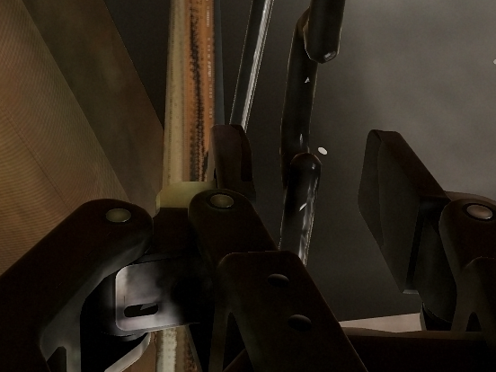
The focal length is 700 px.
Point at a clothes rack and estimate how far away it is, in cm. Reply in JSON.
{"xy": [191, 130], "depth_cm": 27.7}
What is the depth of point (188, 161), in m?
0.267
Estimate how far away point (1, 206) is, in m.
0.637
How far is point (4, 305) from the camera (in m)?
0.097
